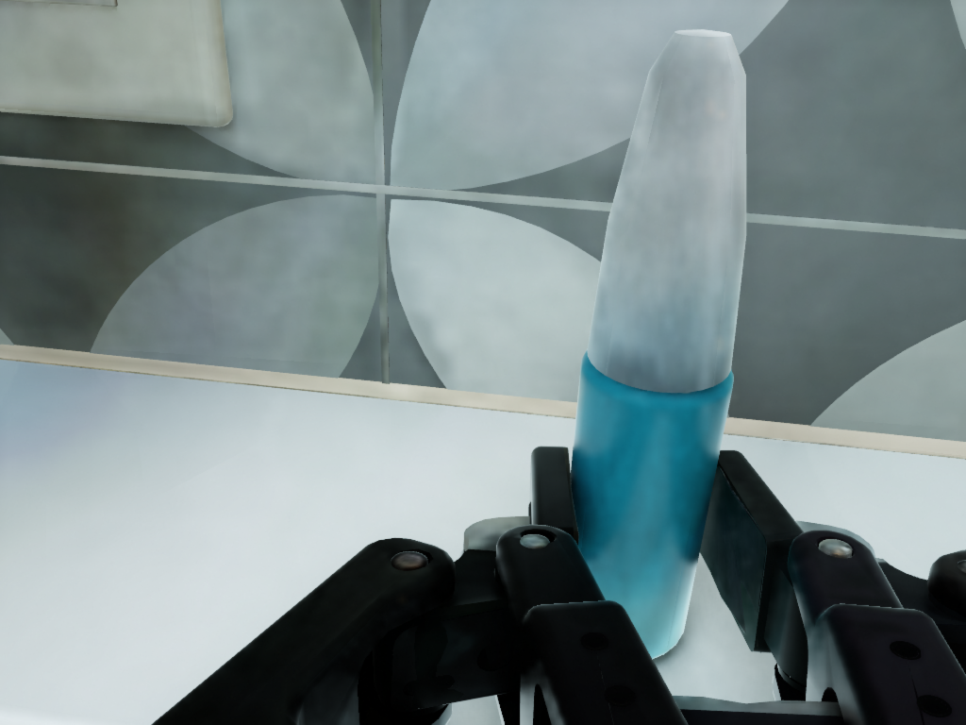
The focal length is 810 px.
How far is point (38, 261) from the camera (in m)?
0.24
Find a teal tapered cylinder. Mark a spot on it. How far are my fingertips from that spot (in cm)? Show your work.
Where the fingertips would meet: pixel (630, 490), depth: about 16.6 cm
Teal tapered cylinder: pixel (670, 207), depth: about 12.0 cm
Forward = object depth - fingertip depth = 12.0 - 16.6 = -4.6 cm
Right of the fingertips: about -0.3 cm
Down from the fingertips: about -4.9 cm
Straight-line distance = sqrt(forward^2 + right^2 + down^2) = sqrt((-4.6)^2 + (-0.3)^2 + (-4.9)^2) = 6.7 cm
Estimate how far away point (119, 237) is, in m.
0.24
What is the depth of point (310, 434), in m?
0.23
